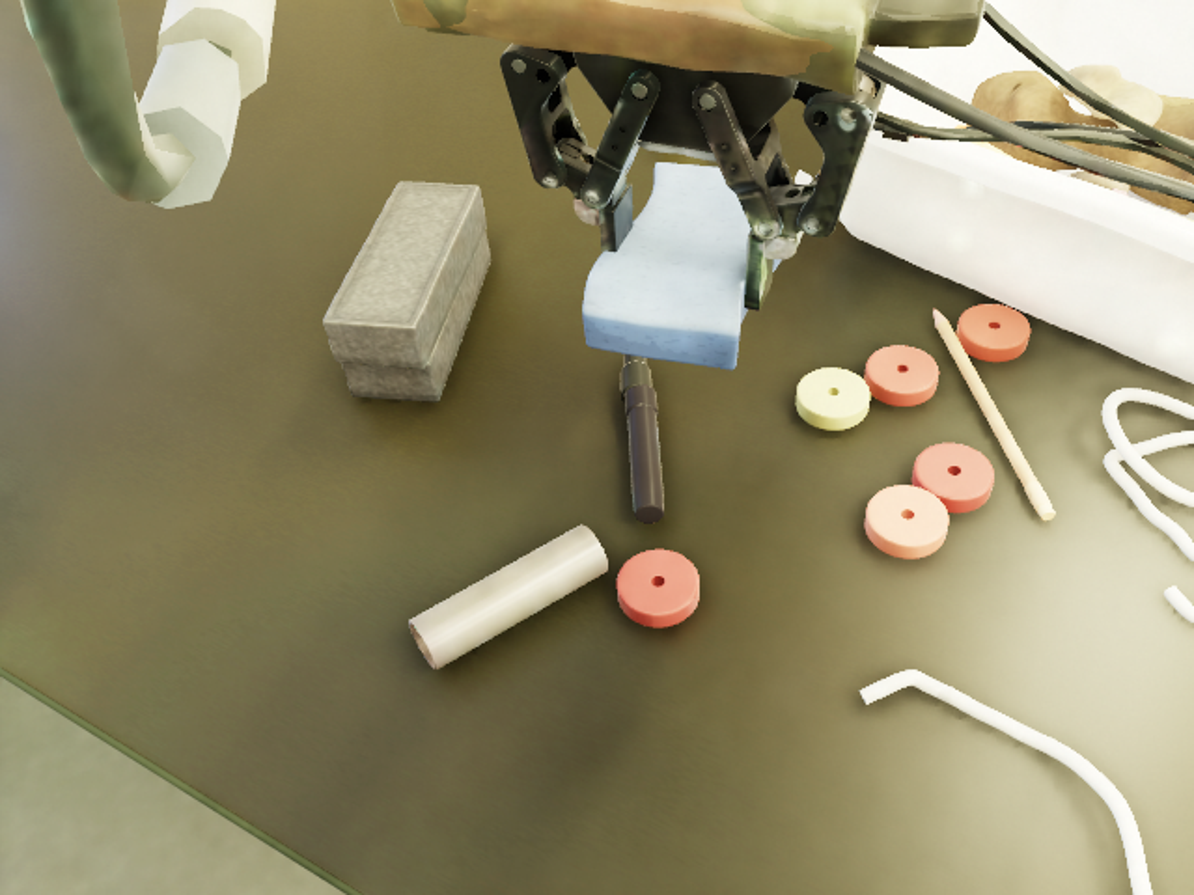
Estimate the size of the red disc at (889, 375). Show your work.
Actual span ≈ 3.7 cm
Edges: (864, 375), (938, 375)
Span in the image = 938 − 864 = 74 px
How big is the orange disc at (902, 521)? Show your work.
Actual span ≈ 3.7 cm
Edges: (865, 514), (947, 530)
Span in the image = √((947 − 865)² + (530 − 514)²) = 84 px
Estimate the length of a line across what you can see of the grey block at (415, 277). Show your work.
Actual span ≈ 5.6 cm
Edges: (359, 253), (456, 295)
Span in the image = √((456 − 359)² + (295 − 253)²) = 106 px
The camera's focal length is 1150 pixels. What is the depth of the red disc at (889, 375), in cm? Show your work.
Distance from the camera = focal length × actual span / span in the image = 1150 × 3.7 / 74 = 57.5 cm
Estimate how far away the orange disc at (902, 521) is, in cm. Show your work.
Distance from the camera = focal length × actual span / span in the image = 1150 × 3.7 / 84 = 50.7 cm
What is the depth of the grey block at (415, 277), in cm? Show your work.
Distance from the camera = focal length × actual span / span in the image = 1150 × 5.6 / 106 = 60.8 cm
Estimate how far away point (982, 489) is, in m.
0.535
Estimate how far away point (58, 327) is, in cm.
69.0
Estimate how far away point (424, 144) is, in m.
0.801
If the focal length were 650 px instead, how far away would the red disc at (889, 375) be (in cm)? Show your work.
Distance from the camera = focal length × actual span / span in the image = 650 × 3.7 / 74 = 32.5 cm
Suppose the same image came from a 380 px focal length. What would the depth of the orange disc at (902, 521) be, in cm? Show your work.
Distance from the camera = focal length × actual span / span in the image = 380 × 3.7 / 84 = 16.7 cm
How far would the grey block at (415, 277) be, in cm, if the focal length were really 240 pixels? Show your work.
Distance from the camera = focal length × actual span / span in the image = 240 × 5.6 / 106 = 12.7 cm
